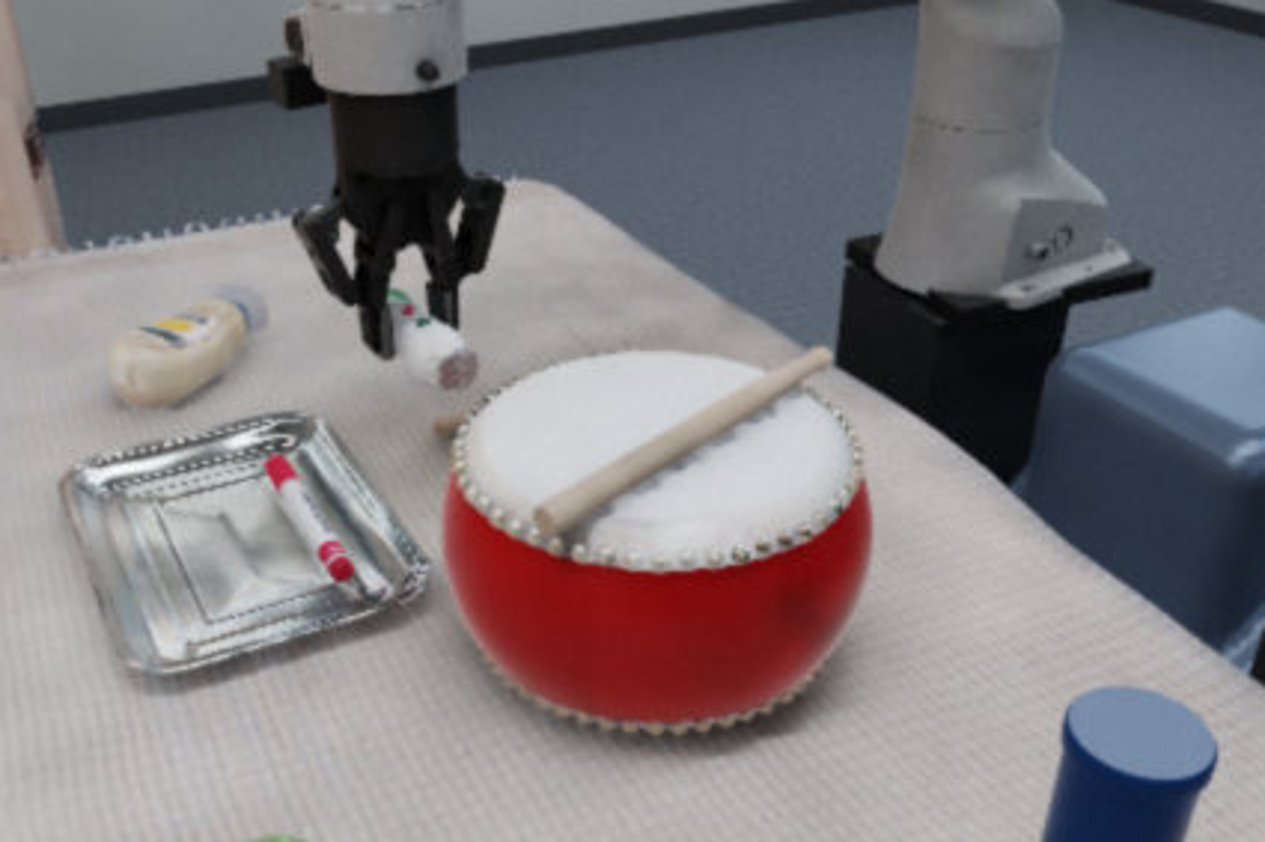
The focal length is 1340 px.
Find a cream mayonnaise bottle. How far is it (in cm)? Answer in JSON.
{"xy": [209, 334], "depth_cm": 104.3}
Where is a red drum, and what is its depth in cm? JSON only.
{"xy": [706, 548], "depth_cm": 64.0}
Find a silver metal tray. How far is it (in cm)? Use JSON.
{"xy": [177, 504], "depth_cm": 90.6}
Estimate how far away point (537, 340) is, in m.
1.110
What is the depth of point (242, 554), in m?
0.853
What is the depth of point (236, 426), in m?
0.962
